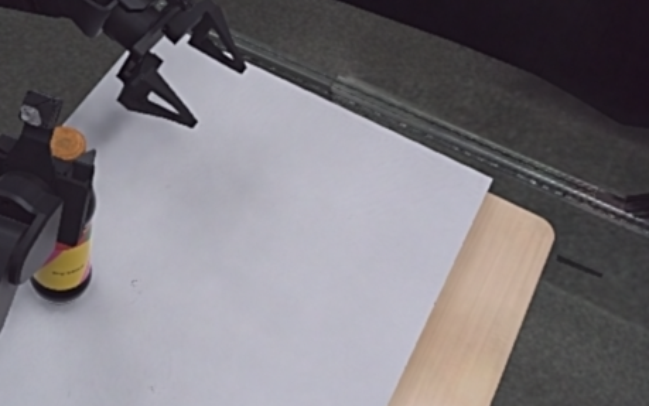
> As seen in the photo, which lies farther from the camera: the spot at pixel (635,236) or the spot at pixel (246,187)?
The spot at pixel (635,236) is the more distant one.
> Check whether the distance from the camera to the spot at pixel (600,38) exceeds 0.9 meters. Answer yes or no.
Yes
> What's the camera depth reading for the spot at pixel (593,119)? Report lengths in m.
Depth: 2.41 meters.
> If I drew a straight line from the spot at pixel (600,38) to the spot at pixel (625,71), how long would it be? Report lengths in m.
Around 0.09 meters, point to point.
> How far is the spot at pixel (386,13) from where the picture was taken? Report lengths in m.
The spot at pixel (386,13) sits about 2.43 meters away.
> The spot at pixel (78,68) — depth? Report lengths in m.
It's about 2.20 meters away.
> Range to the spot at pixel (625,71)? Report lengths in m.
2.27 meters or so.
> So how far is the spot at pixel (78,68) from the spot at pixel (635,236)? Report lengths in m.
It's about 1.21 meters.
